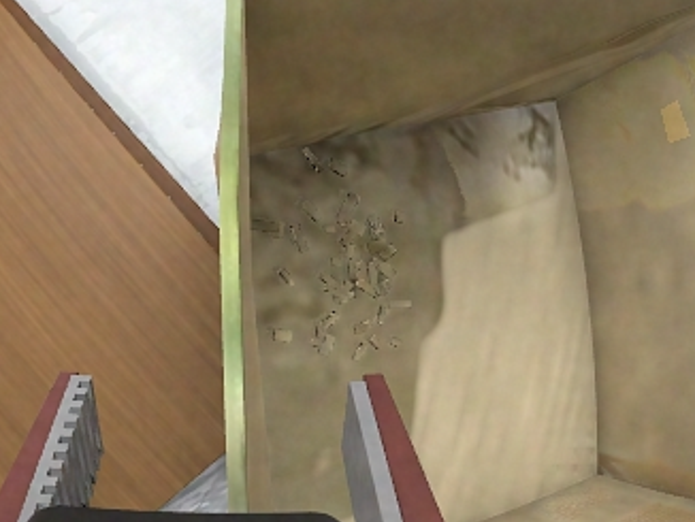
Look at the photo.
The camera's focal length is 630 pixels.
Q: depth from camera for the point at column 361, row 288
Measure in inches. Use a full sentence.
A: The distance from the camera to the point at column 361, row 288 is 11.8 inches.
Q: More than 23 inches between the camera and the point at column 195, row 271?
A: no
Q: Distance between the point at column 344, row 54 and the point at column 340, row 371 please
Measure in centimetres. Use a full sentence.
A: In the real scene, the point at column 344, row 54 and the point at column 340, row 371 are separated by 15.3 centimetres, point to point.
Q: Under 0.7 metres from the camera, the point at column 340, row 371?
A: yes
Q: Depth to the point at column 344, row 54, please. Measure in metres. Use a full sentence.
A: The estimated depth of the point at column 344, row 54 from the camera is 0.203 metres.
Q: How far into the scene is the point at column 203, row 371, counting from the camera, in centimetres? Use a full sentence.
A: The z-distance from the camera to the point at column 203, row 371 is 32.5 centimetres.
